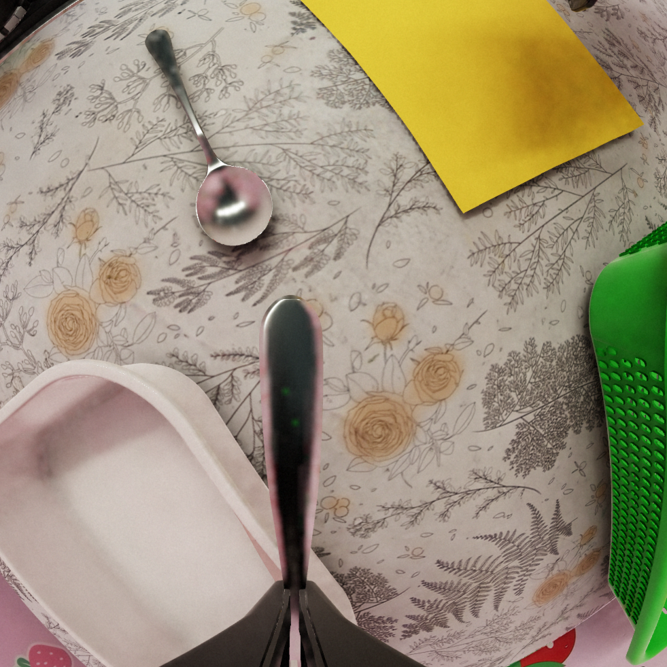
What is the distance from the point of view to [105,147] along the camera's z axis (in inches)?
6.13

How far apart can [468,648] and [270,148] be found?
40.4 cm

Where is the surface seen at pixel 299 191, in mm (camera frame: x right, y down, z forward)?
(-16, -71, 169)

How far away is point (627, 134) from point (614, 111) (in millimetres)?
20

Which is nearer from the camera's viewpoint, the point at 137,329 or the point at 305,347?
the point at 305,347

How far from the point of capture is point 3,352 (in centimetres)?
16.0

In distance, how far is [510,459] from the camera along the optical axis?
194 millimetres

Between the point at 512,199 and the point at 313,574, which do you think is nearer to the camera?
the point at 313,574

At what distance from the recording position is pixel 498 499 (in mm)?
196

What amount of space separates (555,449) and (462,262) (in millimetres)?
137

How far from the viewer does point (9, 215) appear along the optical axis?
0.152 meters

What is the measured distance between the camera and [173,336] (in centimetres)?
17.0

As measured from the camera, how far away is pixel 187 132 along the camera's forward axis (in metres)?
0.160

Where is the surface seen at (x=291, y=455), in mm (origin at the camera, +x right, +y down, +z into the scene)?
(-9, 26, 72)

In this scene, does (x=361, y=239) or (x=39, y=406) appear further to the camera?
(x=361, y=239)

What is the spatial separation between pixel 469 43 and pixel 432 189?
11.5 centimetres

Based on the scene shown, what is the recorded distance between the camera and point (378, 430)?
18.4 cm
